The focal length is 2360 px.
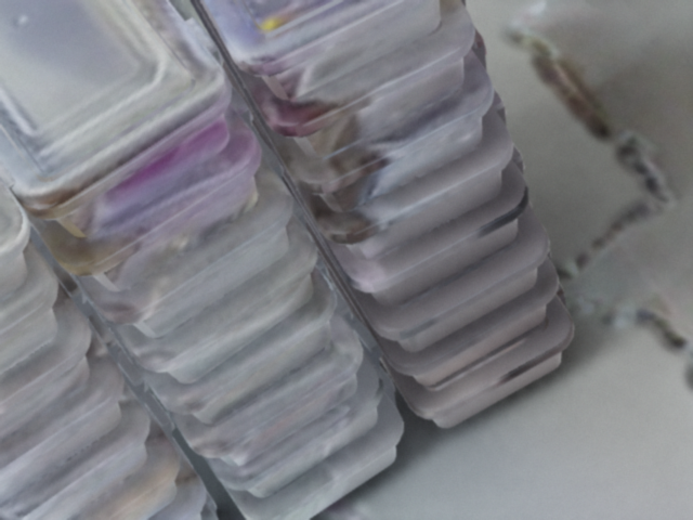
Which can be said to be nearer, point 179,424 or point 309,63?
point 309,63

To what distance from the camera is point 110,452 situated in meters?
0.764

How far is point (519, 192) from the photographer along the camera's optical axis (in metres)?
0.782

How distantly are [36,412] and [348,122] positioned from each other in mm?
132

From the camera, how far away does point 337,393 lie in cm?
81.9

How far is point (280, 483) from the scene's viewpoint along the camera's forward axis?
84.8 centimetres

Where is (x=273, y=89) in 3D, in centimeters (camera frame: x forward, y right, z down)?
(69.2, -2.1, -5.0)

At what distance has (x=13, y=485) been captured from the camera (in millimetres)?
753

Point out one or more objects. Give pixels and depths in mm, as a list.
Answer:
- plastic container [126,241]: 689 mm

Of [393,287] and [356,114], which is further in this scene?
[393,287]

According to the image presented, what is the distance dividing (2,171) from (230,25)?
77 millimetres

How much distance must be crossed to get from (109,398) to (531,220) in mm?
167

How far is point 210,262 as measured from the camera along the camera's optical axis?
2.356 ft

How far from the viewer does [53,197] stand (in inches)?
26.08

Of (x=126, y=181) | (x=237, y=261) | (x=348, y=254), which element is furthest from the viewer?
(x=348, y=254)

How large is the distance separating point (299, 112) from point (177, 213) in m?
0.047

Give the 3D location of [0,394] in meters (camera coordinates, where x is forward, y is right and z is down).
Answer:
(0.706, -0.103, 0.040)

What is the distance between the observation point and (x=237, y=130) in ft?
2.298
